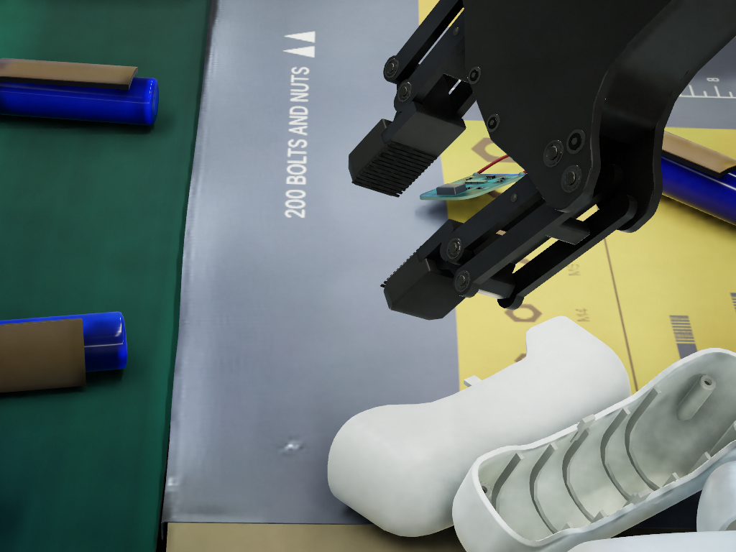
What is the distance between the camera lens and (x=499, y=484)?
0.558m

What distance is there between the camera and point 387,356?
2.126 feet

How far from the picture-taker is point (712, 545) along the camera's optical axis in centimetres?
52.7

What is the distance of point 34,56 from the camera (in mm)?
840

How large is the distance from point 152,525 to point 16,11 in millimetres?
352

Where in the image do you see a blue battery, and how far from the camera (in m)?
(44, 348), 0.632 m

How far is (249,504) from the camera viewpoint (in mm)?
581

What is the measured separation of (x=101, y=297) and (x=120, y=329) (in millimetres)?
49

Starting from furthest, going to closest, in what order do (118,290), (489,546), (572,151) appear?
(118,290), (489,546), (572,151)

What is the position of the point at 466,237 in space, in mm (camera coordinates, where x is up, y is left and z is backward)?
(10, -25, -530)

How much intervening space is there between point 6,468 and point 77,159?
0.190 m

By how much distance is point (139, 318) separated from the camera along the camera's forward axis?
0.677 metres

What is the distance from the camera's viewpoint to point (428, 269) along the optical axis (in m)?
0.539

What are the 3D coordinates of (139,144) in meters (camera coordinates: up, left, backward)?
(0.049, 0.084, -0.779)

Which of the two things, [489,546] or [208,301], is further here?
[208,301]

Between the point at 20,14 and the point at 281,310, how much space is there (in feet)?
0.870

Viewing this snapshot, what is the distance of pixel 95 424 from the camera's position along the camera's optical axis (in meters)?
0.626

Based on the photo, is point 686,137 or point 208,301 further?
point 686,137
